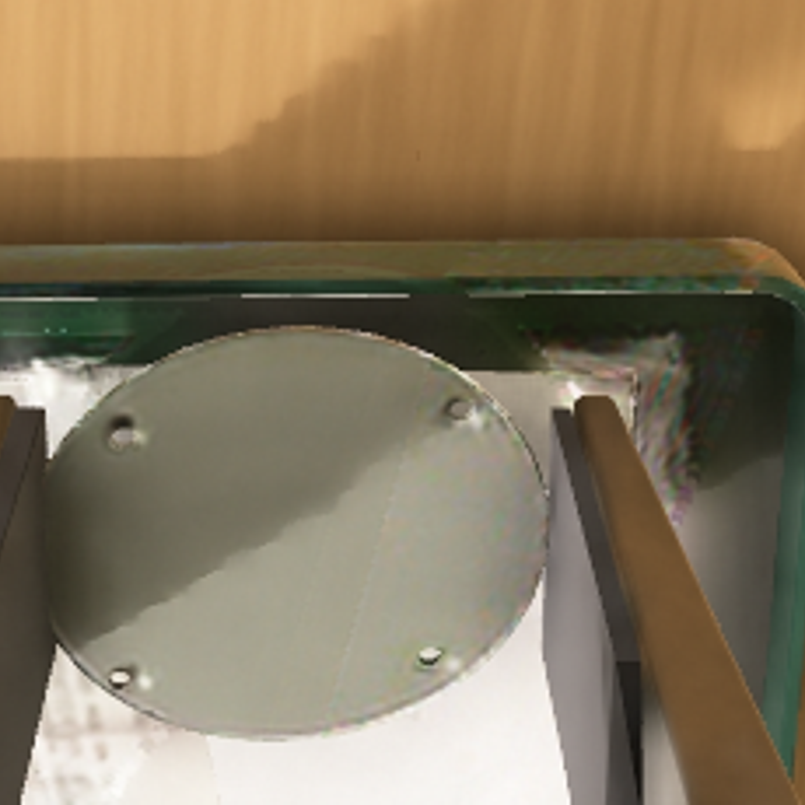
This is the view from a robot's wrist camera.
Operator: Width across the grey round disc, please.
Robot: 5.1cm
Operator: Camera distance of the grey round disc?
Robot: 21.0cm
